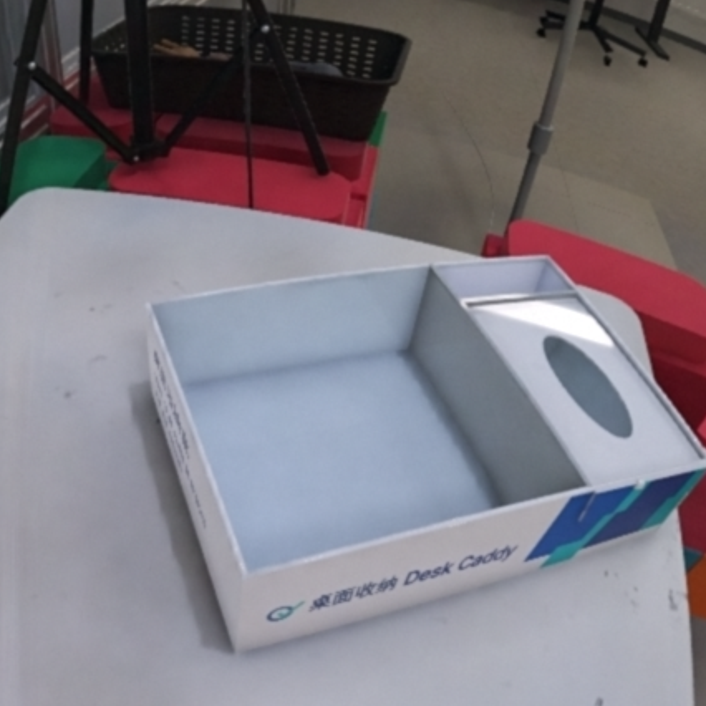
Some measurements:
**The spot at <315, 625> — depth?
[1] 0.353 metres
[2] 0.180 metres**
1

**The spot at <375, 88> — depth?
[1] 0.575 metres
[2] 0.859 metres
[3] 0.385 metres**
2

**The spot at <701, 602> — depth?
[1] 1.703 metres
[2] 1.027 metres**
2

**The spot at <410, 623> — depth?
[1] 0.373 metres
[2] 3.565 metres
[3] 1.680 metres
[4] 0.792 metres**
1

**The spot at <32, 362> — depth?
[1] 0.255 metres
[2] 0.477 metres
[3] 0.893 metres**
2

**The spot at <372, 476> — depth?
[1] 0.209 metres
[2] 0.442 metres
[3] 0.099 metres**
2

